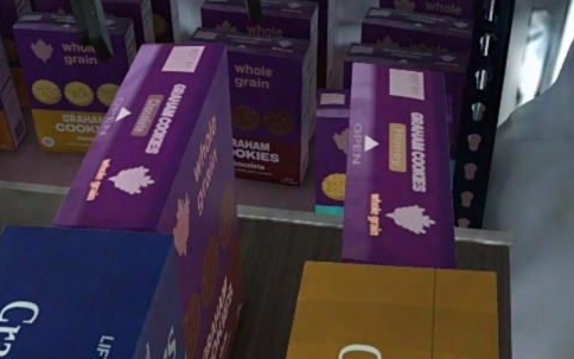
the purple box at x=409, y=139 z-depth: 43 cm.
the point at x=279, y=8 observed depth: 114 cm.
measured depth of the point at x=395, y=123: 44 cm.
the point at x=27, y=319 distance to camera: 32 cm.
